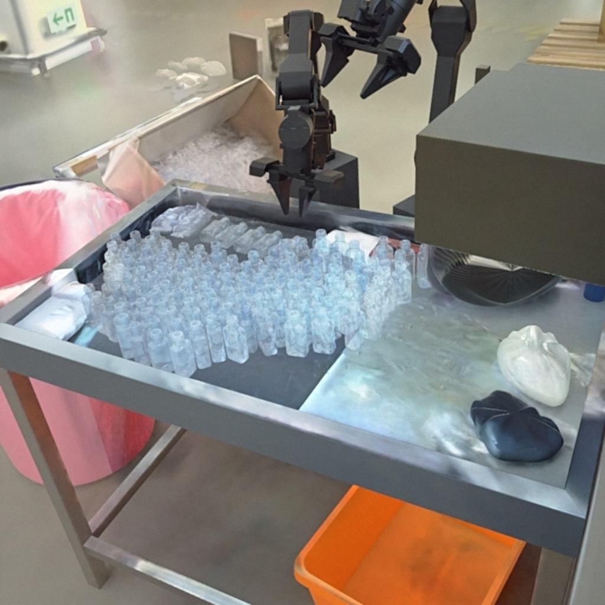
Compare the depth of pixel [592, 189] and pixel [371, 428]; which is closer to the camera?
pixel [592, 189]
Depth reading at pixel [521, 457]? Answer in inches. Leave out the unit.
36.0
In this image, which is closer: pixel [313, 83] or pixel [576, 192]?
pixel [576, 192]
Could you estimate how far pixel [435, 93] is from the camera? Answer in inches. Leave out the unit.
55.2
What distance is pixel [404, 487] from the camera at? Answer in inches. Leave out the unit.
36.1
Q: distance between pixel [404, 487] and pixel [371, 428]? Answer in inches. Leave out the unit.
4.4
